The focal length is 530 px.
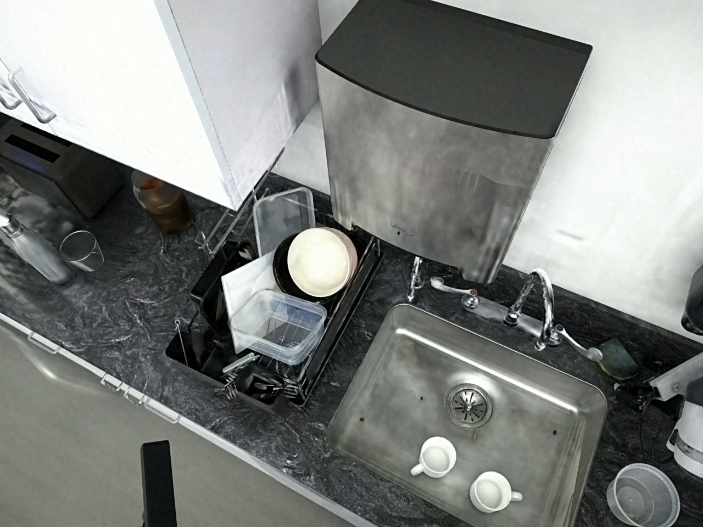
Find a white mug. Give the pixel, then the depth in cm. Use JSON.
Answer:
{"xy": [493, 497], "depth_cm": 120.5}

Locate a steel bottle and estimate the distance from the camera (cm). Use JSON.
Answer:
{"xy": [33, 245], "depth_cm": 121.7}

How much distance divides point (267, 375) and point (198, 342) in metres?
0.16

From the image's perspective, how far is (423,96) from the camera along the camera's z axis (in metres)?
0.67

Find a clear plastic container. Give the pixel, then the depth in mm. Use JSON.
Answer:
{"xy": [265, 317], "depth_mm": 1183}

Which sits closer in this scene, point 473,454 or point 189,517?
point 473,454

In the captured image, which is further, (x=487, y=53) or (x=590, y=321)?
(x=590, y=321)

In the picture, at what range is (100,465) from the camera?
6.465 feet

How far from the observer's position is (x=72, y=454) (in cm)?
199.4

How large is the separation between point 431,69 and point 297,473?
84.0cm

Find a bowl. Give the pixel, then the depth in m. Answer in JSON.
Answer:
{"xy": [308, 260], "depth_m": 1.220}

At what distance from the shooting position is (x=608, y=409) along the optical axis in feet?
3.79

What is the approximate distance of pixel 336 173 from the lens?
2.925ft

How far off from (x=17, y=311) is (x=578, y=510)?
4.486 ft

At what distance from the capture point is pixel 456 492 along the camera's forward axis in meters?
1.22

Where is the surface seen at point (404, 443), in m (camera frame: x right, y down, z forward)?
(0.127, 0.431, 1.278)

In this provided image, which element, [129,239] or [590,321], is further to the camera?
[129,239]

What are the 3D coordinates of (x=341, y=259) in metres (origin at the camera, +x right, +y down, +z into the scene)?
(-0.023, -0.008, 1.197)

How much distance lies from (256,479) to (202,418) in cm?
86.1

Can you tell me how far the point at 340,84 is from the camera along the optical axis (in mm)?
707

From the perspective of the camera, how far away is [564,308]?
4.030 ft
